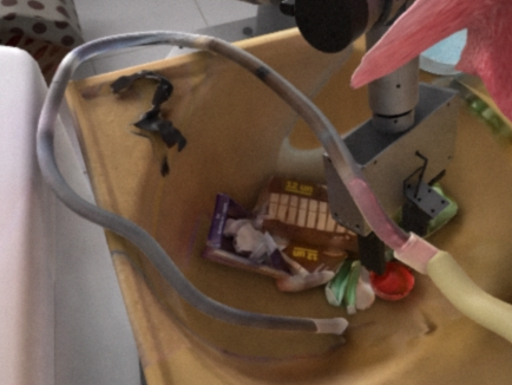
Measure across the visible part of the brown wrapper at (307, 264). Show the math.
Actual size ≈ 6.3 cm
Edges: (303, 290), (312, 243)
Apparent size = sqrt((312 - 303)^2 + (290 - 243)^2) = 48 px
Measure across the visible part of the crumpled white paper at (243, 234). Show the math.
Actual size ≈ 6.0 cm
Edges: (231, 218), (259, 256)
Apparent size = sqrt((259 - 231)^2 + (256 - 218)^2) = 47 px
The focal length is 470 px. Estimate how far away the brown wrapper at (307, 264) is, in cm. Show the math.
Depth = focal length * actual size / apparent size = 470 * 6.3 / 48 = 61.7 cm
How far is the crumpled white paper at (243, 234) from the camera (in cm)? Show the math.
Depth = focal length * actual size / apparent size = 470 * 6.0 / 47 = 60.0 cm
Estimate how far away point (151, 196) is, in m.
0.506
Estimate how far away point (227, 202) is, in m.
0.577
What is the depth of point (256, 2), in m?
0.402
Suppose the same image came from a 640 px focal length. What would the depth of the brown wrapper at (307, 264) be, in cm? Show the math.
Depth = focal length * actual size / apparent size = 640 * 6.3 / 48 = 84.0 cm
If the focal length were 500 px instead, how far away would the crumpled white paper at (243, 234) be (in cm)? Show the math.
Depth = focal length * actual size / apparent size = 500 * 6.0 / 47 = 63.8 cm
